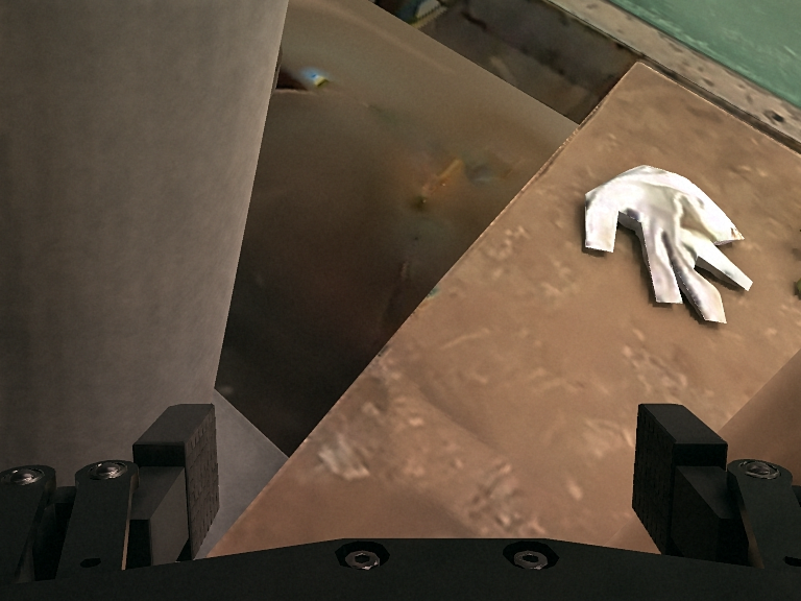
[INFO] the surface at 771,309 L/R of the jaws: right
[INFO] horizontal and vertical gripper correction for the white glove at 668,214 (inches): 6 to the right, 0 up
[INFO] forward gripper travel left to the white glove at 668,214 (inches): 13
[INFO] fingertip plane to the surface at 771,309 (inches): 12
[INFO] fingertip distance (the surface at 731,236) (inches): 15
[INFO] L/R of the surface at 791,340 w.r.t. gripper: right
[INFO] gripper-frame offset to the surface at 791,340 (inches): 8 to the right, 2 down, 12 forward
